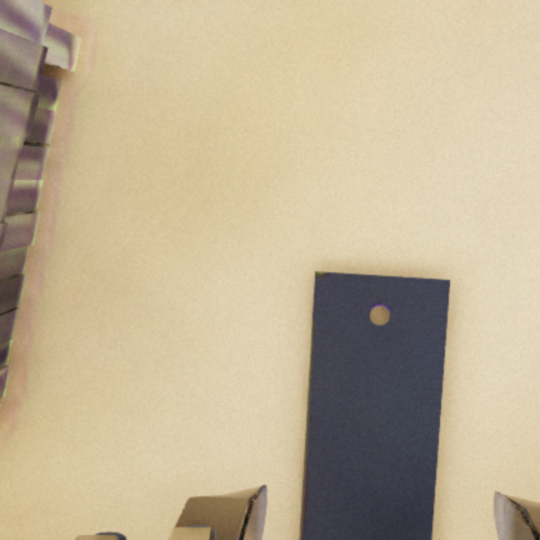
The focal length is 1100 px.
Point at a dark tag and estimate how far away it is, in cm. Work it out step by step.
Location: (398, 366)
Edges: (307, 405), (441, 413)
Apparent size = √((441 − 307)² + (413 − 405)²) = 134 px
Real size ≈ 3.1 cm
Depth = focal length × real size ÷ apparent size = 1100 × 3.1 ÷ 134 = 25.4 cm
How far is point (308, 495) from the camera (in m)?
0.259
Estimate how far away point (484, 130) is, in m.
0.252
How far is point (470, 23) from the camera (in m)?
0.250
